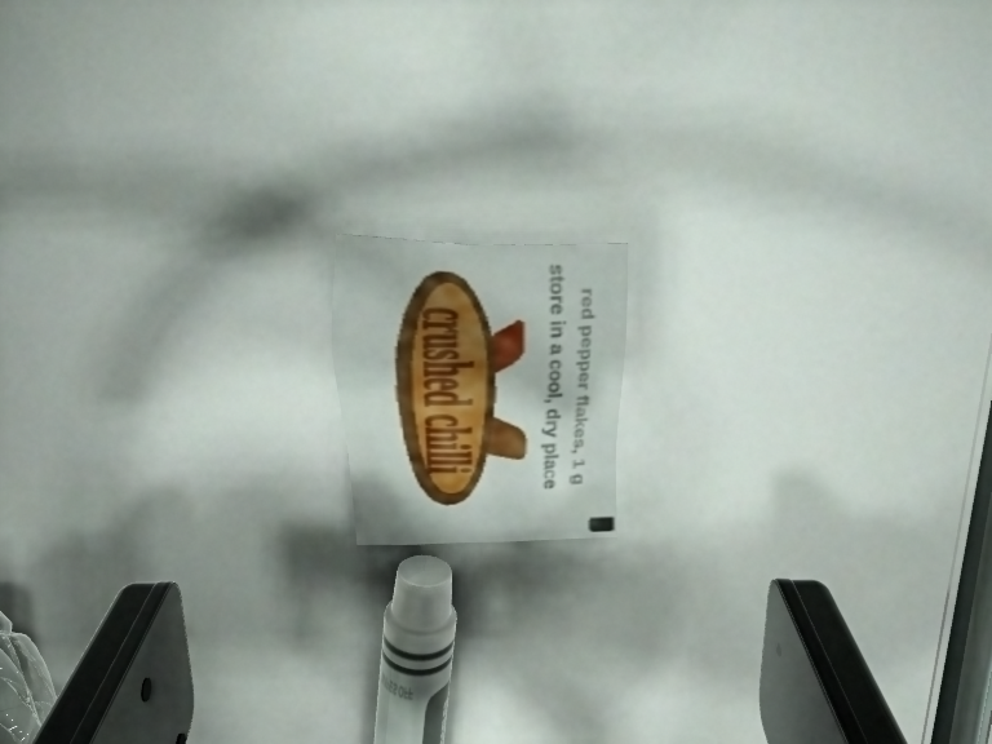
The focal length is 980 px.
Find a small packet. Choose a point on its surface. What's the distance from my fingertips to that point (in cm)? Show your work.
Where the fingertips would meet: pixel (478, 604), depth ≈ 13.1 cm
Small packet: pixel (519, 359), depth ≈ 17.2 cm
Ahead = object depth - fingertip depth = 17.2 - 13.1 = 4.1 cm
Right of the fingertips ≈ 0.7 cm
Down from the fingertips ≈ -3.3 cm
Distance = sqrt(ahead^2 + right^2 + down^2) = sqrt(4.1^2 + 0.7^2 + (-3.3)^2) = 5.3 cm
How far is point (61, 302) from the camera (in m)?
0.171
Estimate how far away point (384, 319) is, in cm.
16.9
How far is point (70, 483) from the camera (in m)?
0.186
